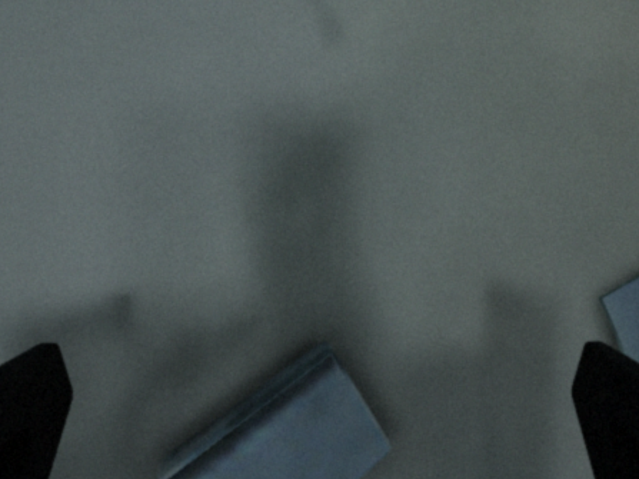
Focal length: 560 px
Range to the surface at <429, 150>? The depth is 162 mm.
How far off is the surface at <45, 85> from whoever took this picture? Somewhere near 141 mm.
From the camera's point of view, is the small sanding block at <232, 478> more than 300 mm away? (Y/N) N
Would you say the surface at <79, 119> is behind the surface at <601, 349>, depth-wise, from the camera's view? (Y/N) Y
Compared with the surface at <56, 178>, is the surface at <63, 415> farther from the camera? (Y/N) N
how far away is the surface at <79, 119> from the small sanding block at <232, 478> I'd say 103 mm.
